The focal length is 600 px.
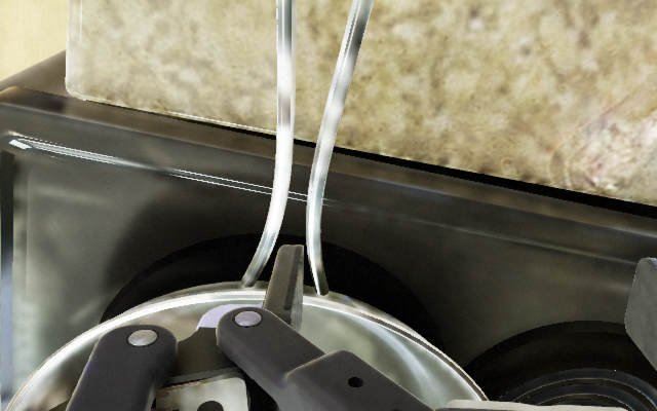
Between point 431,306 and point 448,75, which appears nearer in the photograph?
point 448,75

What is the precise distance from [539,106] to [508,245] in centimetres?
8.2

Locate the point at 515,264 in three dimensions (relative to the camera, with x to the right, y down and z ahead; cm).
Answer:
(11.3, 3.6, 36.1)

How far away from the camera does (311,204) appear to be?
0.795ft

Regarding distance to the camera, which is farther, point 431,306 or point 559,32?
point 431,306

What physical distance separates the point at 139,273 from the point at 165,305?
0.332ft

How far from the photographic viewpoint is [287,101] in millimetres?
204

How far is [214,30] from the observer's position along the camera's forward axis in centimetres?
31.9

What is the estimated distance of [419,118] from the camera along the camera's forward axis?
0.34 metres

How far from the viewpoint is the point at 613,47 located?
1.071 ft

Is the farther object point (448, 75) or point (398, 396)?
point (448, 75)

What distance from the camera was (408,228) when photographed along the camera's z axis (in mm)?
349

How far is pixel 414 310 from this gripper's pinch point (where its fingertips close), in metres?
0.20

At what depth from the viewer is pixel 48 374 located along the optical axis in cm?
29.2

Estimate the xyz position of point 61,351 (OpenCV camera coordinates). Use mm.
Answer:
(-123, 67, 275)

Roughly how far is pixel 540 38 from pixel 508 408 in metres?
0.27

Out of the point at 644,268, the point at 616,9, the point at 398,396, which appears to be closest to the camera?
the point at 398,396

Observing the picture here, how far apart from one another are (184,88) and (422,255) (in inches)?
6.58

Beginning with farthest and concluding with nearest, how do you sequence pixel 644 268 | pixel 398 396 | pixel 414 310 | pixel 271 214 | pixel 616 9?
pixel 414 310 > pixel 616 9 > pixel 271 214 > pixel 644 268 > pixel 398 396

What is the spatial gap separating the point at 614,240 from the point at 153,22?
284 mm

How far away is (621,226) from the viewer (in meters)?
0.35

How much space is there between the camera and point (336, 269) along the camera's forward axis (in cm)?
35.2

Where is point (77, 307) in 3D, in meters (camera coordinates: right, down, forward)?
(-0.154, 0.063, 0.368)

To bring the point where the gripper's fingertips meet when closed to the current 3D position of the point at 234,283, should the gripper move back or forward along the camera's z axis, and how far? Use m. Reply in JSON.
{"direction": "forward", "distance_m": 0.123}

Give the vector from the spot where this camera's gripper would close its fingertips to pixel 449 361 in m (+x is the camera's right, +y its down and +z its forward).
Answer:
(0.020, 0.057, 0.112)

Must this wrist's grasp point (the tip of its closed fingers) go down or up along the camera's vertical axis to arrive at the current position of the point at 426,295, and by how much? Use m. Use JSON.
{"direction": "down", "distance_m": 0.040}

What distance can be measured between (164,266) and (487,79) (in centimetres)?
21.2
